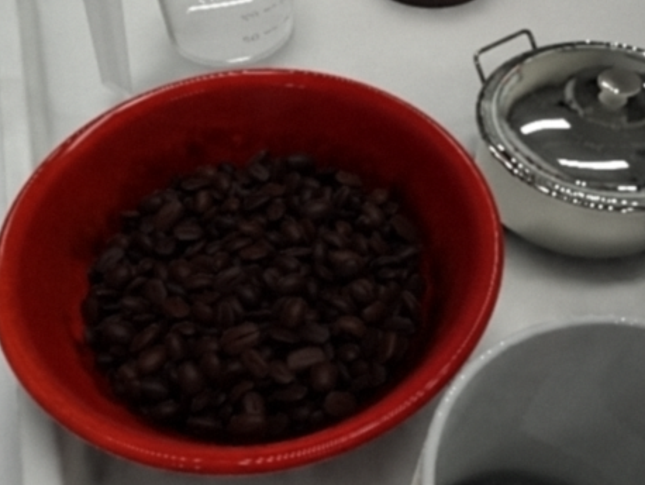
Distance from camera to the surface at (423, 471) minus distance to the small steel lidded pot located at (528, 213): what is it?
-143 millimeters

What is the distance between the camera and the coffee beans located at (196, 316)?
215 millimeters

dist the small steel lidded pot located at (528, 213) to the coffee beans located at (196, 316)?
135 millimeters

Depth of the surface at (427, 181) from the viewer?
239 millimeters

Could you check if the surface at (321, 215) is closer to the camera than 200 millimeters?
Nope

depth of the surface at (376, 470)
213 millimeters

